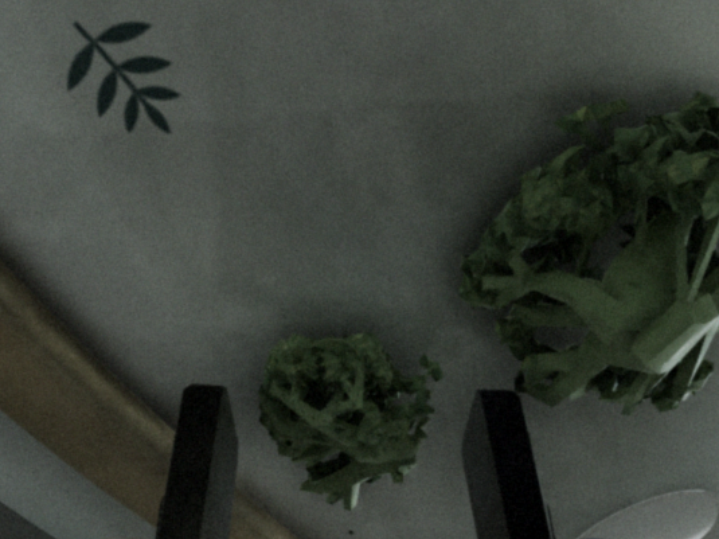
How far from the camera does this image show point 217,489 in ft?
0.32

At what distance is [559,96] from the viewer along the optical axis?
3.69 inches

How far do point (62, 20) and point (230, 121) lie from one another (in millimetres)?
29

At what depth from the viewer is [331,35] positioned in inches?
3.39

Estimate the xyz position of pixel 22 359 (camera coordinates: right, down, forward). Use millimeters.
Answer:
(-61, 17, 108)

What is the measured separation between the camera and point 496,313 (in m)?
0.12

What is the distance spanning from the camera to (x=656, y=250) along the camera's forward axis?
0.08 meters

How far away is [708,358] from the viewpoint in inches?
5.18

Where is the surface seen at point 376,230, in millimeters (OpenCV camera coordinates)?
(3, -6, 105)

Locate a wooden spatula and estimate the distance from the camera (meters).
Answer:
(65, 413), 0.117 meters

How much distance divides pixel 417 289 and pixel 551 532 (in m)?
0.05

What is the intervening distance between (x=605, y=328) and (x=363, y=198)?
0.04 meters

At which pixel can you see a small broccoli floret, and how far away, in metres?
(319,372), 0.099 metres

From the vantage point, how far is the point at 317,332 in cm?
11.7

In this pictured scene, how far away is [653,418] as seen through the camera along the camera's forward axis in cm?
14.2

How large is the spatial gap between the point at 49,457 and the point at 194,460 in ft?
0.21
